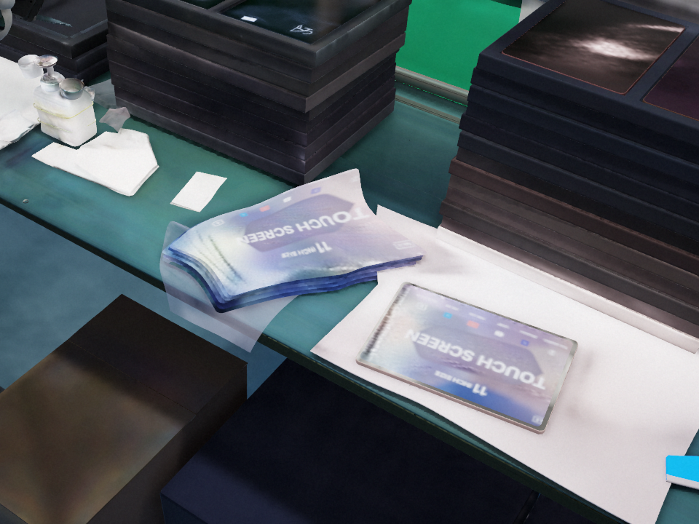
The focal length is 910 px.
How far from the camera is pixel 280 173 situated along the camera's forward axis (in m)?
1.481

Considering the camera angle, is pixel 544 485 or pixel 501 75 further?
pixel 501 75

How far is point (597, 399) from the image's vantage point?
3.842 ft

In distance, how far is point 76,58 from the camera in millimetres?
1640

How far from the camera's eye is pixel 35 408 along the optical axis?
1.459 meters

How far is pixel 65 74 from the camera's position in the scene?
1.658 m

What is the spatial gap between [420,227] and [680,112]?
0.438m

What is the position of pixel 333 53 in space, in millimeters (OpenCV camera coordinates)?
(-23, -309, 1349)

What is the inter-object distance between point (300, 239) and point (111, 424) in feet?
1.421

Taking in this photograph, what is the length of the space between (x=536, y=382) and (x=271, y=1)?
28.57 inches

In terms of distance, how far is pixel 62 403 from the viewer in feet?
4.820

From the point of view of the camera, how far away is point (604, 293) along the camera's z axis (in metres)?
1.269

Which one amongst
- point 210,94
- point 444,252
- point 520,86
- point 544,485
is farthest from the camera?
point 210,94

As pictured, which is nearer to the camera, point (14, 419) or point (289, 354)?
point (289, 354)

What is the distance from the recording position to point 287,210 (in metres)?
1.392

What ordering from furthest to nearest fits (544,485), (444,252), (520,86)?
(444,252) → (520,86) → (544,485)

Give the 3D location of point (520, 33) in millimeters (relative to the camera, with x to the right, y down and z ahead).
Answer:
(232, -311, 1239)

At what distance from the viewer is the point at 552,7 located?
4.310 feet

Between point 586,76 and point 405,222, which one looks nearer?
point 586,76

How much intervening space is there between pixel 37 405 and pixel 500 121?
857mm

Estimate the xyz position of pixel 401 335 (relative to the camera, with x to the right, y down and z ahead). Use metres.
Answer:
(0.070, 0.099, 1.230)

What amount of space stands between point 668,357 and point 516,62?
17.45 inches

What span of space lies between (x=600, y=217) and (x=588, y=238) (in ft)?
0.118
